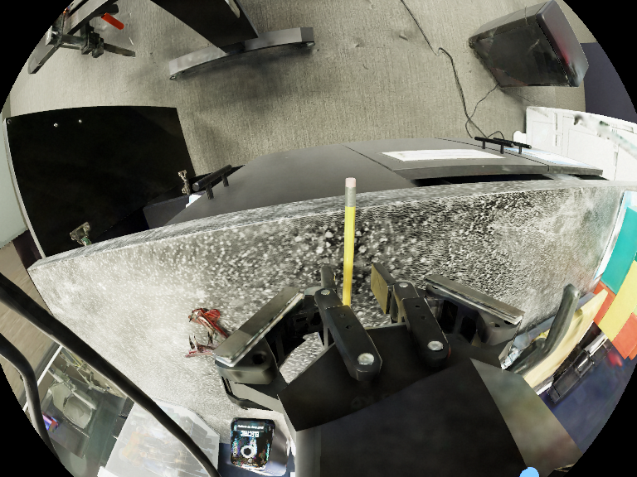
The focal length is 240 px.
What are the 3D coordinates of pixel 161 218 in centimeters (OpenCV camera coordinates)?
(-43.4, -5.6, 54.9)

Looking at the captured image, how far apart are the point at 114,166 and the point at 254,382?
0.648 metres

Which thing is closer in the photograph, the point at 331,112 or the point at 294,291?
the point at 294,291

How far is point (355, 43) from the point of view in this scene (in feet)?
2.442

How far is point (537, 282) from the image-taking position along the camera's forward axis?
0.744ft

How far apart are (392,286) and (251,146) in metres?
0.961

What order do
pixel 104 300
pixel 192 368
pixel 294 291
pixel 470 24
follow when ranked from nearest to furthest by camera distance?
pixel 294 291 < pixel 104 300 < pixel 192 368 < pixel 470 24

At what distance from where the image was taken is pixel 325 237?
0.178 meters

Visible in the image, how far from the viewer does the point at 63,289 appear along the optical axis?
7.62 inches

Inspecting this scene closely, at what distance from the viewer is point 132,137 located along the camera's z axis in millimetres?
488

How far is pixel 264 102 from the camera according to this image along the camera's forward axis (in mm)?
849

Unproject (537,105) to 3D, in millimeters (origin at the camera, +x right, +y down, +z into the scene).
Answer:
(1332, -808, 816)

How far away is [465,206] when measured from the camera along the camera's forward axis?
171 millimetres

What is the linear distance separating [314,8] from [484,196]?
1072 millimetres

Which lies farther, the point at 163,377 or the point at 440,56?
the point at 440,56

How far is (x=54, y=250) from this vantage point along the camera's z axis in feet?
0.765

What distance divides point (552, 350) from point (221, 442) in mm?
785
